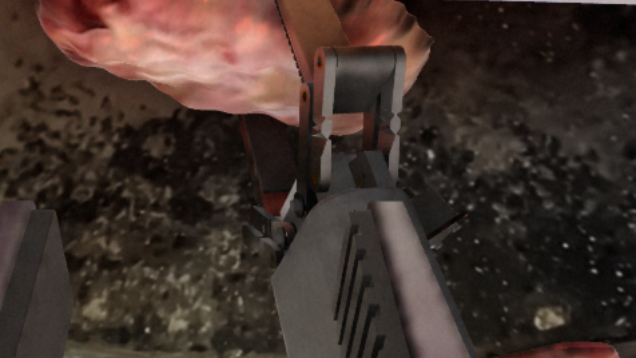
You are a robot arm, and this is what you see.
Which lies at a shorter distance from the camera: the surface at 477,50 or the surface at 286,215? the surface at 286,215
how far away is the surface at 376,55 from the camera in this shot 23.9 cm
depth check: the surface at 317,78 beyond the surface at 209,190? no
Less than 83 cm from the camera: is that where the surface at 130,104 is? yes
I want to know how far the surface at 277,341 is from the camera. 38.9 cm
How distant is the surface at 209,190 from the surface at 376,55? 17.5 cm
